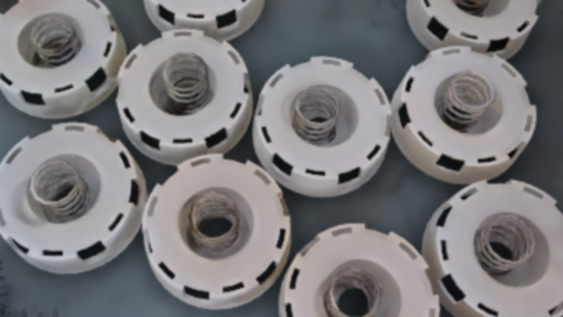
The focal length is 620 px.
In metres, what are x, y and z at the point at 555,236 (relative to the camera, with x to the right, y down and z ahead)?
(0.117, 0.033, 0.272)

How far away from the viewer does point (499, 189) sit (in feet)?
0.92

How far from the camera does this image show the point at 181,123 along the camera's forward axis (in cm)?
28.5

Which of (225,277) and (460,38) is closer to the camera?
(225,277)

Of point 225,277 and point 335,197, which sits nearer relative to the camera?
point 225,277

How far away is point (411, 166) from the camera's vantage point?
0.994 ft

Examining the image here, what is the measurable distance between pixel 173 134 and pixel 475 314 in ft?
0.49

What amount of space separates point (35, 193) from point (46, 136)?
3.1 cm

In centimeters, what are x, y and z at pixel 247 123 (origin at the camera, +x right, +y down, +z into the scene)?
(-1.7, -1.7, 30.4)

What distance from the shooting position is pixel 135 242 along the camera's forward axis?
0.28 m

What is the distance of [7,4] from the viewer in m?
0.33

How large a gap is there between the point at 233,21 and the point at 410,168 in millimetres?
120

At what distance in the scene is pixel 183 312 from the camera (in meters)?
0.27

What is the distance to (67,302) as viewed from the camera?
27.2 cm

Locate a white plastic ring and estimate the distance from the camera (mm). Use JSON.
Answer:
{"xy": [28, 67], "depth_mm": 292}

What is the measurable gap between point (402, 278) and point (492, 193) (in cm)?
5.7

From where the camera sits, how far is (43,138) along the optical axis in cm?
27.9

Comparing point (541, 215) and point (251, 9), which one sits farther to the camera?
point (251, 9)
